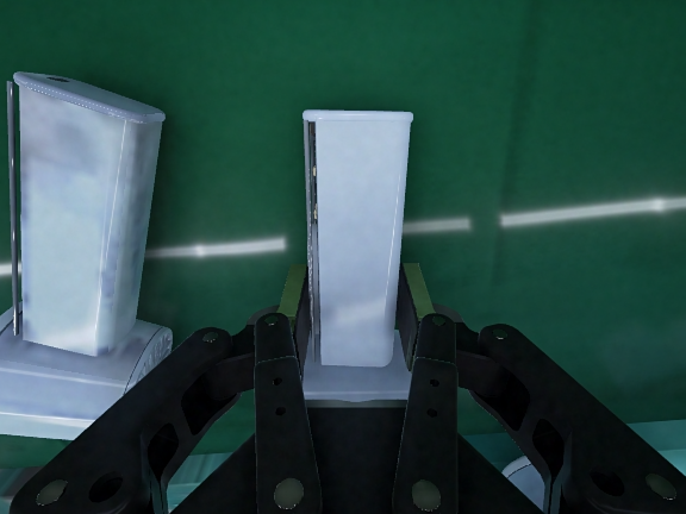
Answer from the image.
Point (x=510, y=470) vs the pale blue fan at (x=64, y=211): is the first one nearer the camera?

Nope.

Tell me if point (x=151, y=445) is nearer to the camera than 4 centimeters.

Nope.

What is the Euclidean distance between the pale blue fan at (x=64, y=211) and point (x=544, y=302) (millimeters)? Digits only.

217

